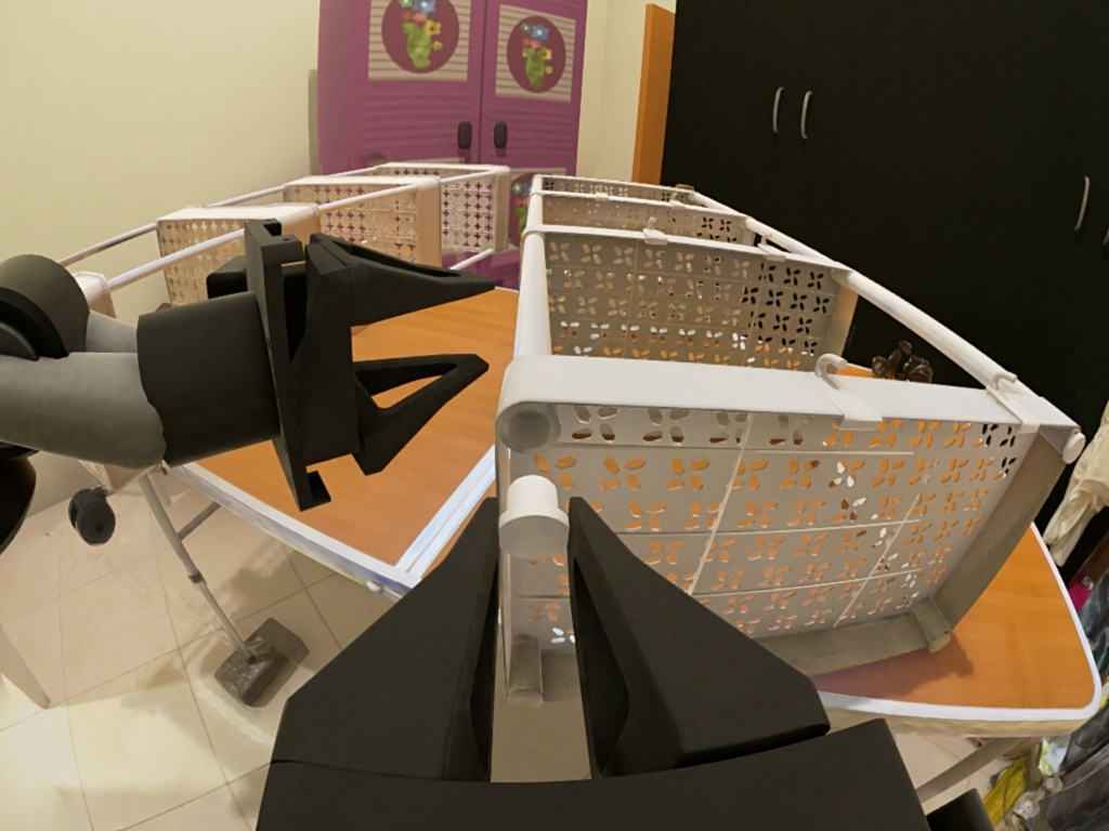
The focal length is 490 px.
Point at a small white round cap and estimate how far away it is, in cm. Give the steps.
Location: (532, 539)
Endpoints: (530, 558), (539, 476)
Apparent size = sqrt((539 - 530)^2 + (558 - 476)^2) = 82 px
Physical size ≈ 2.1 cm
Distance from the camera = focal length * physical size / apparent size = 490 * 2.1 / 82 = 12.5 cm
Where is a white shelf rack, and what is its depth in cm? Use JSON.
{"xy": [428, 226], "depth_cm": 74.9}
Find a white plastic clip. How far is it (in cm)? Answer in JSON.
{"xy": [1021, 413], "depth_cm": 15.9}
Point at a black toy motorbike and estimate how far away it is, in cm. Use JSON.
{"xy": [881, 366], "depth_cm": 63.9}
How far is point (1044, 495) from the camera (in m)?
0.189
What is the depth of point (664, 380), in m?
0.159
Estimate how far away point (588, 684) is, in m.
0.091
